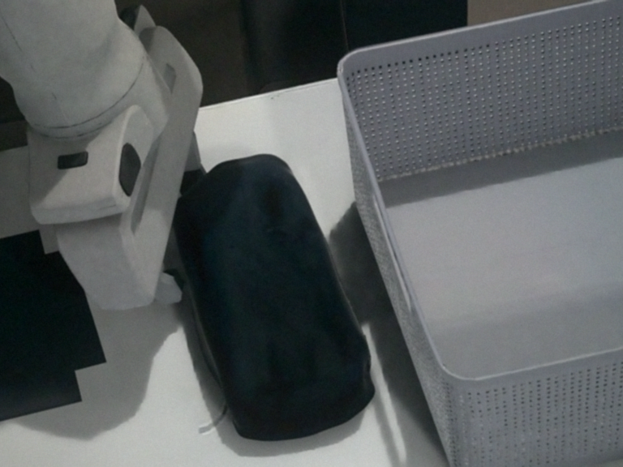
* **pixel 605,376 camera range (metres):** 2.1
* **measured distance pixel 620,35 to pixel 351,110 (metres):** 0.2
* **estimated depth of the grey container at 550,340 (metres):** 2.2
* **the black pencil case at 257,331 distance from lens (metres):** 2.2
